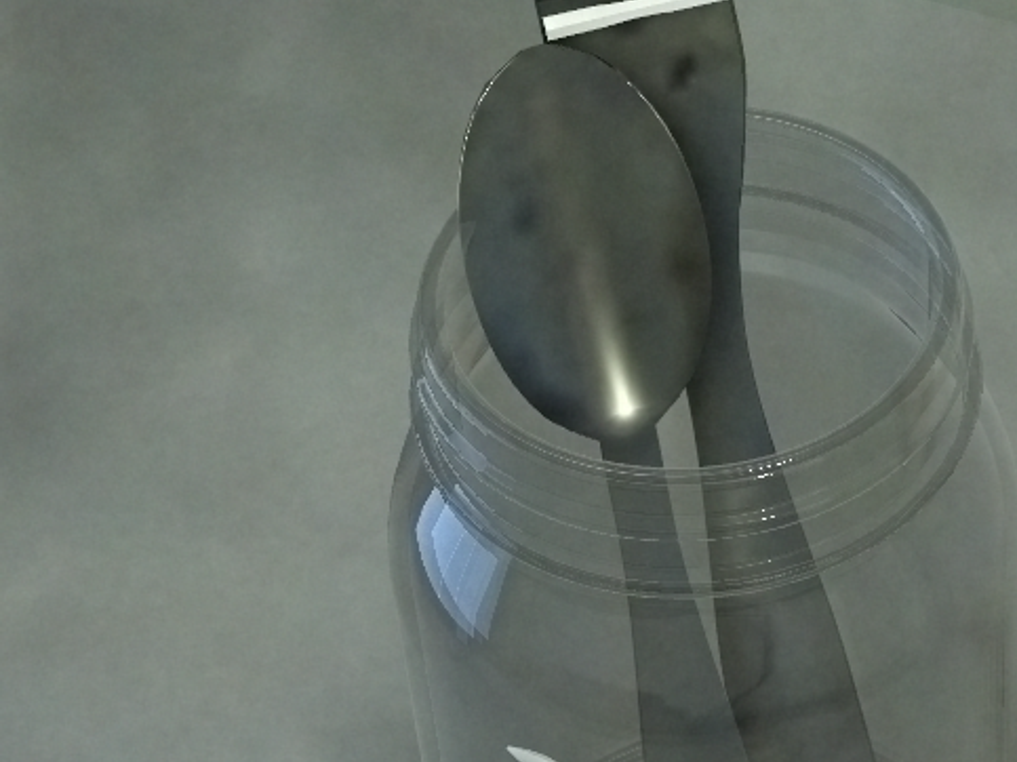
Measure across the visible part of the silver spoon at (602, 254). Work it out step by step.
Physical size: about 3.0 cm
Edges: (465, 272), (707, 241)
Size in the image = sqrt((707 - 465)^2 + (272 - 241)^2) = 244 px
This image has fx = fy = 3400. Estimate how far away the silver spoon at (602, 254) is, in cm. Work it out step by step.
Depth = focal length * physical size / size in the image = 3400 * 3.0 / 244 = 41.8 cm
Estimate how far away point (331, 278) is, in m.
0.599
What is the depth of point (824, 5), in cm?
65.0
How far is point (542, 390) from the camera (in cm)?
41.6
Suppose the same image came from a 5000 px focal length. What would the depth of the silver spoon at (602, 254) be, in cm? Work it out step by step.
Depth = focal length * physical size / size in the image = 5000 * 3.0 / 244 = 61.5 cm
